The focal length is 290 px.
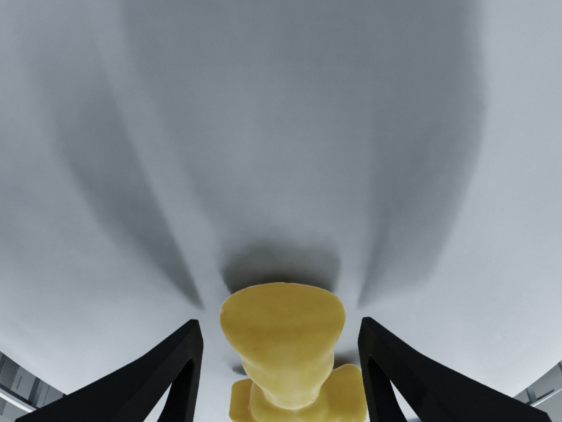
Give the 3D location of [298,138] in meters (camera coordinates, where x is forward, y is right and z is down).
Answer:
(0.068, 0.004, -0.017)

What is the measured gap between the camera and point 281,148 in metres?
0.070

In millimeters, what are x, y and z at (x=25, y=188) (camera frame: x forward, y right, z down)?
(73, -88, -8)

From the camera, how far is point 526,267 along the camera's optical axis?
0.347 ft

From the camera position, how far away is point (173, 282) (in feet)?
0.331

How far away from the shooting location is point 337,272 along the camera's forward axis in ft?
0.324

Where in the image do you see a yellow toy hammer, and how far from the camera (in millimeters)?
[271,341], 80 millimeters

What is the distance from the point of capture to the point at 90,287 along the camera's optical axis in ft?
0.345

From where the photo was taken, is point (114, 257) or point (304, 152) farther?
point (114, 257)

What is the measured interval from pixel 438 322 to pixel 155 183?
0.470 ft

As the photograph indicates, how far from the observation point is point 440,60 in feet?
0.181

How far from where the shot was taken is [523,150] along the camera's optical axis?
0.225 ft

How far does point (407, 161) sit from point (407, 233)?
27mm

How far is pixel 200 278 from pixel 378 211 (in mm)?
65

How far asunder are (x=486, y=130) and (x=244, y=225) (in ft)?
0.248

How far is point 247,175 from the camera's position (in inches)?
2.92

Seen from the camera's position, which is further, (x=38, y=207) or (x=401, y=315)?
(x=401, y=315)

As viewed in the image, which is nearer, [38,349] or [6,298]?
[6,298]
